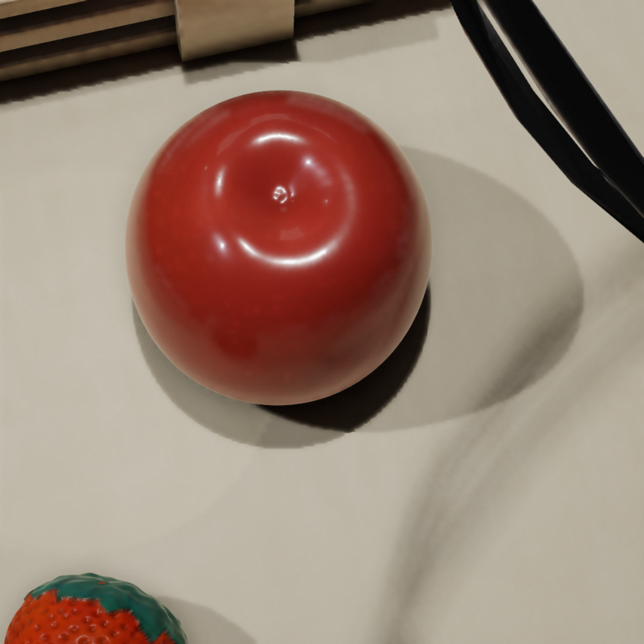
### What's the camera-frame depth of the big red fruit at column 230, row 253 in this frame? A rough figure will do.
approximately 55 cm

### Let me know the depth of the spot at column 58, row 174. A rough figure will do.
approximately 63 cm

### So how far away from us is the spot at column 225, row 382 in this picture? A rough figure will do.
approximately 58 cm

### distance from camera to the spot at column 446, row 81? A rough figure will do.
approximately 64 cm

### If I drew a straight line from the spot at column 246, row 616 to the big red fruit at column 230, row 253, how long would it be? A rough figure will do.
approximately 10 cm

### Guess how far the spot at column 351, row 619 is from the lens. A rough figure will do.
approximately 60 cm

